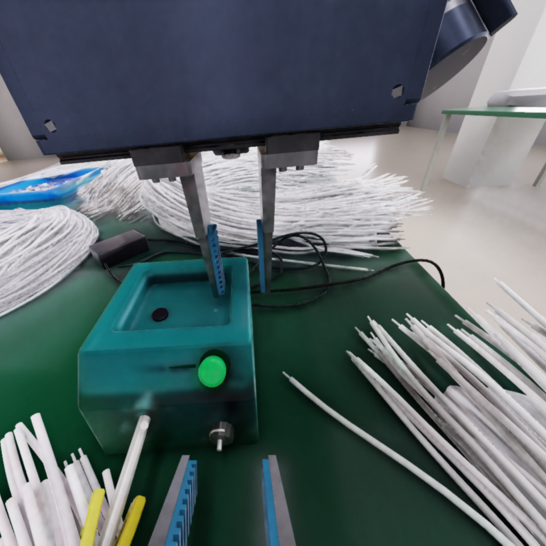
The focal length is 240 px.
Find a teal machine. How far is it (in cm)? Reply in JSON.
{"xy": [164, 398], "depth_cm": 13.3}
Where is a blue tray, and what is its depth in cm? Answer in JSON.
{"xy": [5, 196], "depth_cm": 69.0}
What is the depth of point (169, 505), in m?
0.09
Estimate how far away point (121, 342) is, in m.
0.14
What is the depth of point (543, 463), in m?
0.11
